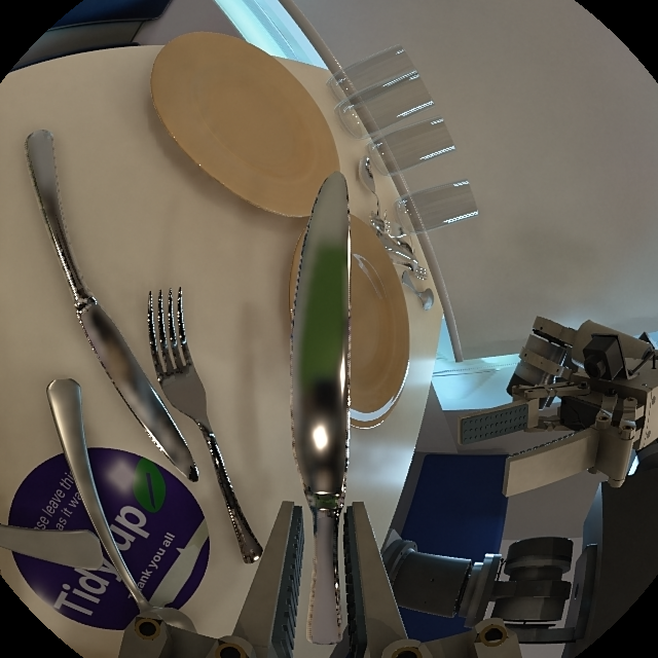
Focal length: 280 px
**Please report the distance between the lens and the steel knife at pixel (155, 409). [centimeters] Roughly is fine. Number only.**
13

**Of the two, the spot at pixel (307, 233) and the clear glass at pixel (426, 137), which one is farther back?**
clear glass at pixel (426, 137)

**The spot at pixel (158, 100) and the tan plate at pixel (207, 117): which one is nearer to the camera?**
spot at pixel (158, 100)

**camera to the steel fork at pixel (181, 390) longer than camera to the steel spoon at pixel (68, 398)? (yes/no)**
yes

**How far into the scene is the spot at pixel (341, 398), counting from the camera, in centimeters? Roughly is fine. Number only.**
9

**Give me the range from the camera to the spot at pixel (565, 475). [centimeters] Roughly is fine. Number only.**
9

